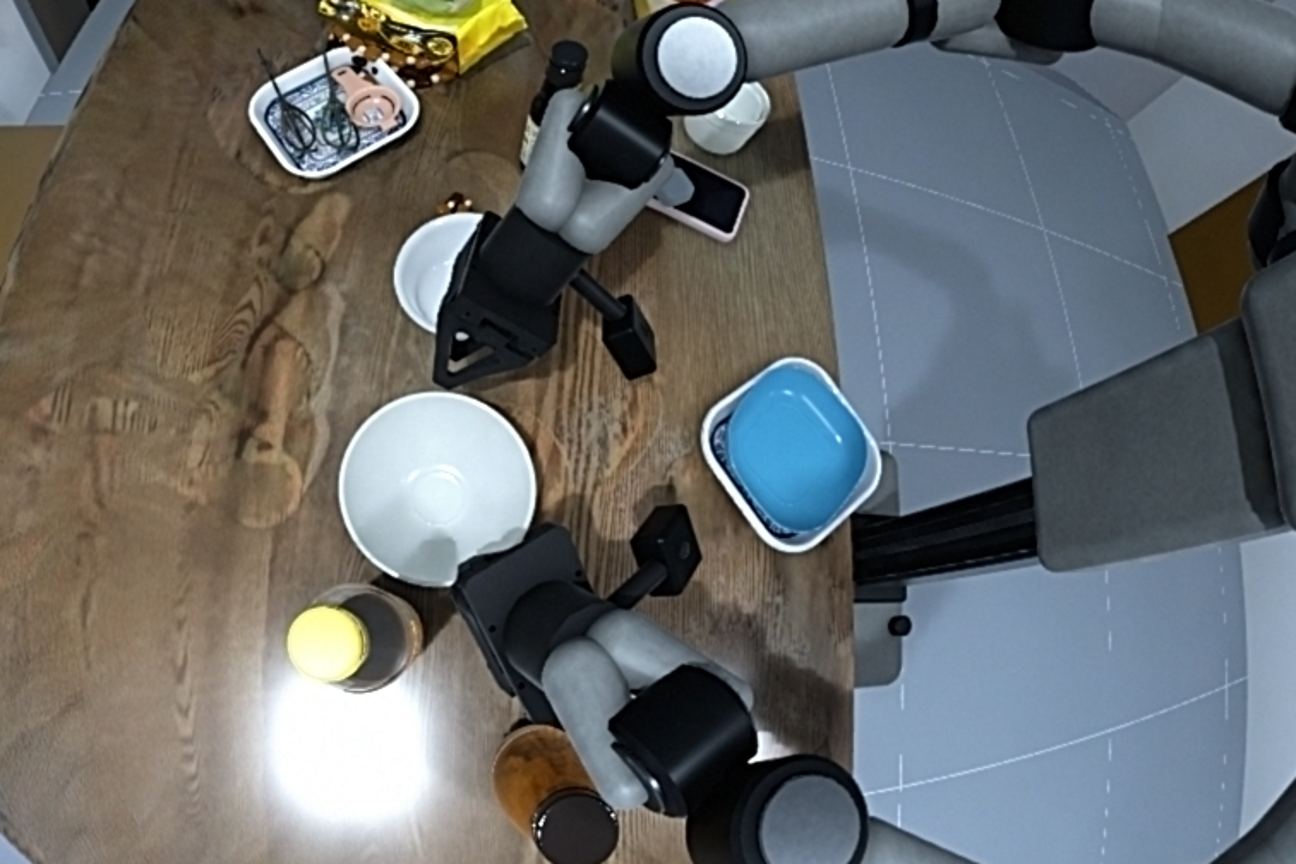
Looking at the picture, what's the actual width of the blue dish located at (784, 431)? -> ~13.0 cm.
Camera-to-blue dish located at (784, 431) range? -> ~61.2 cm.
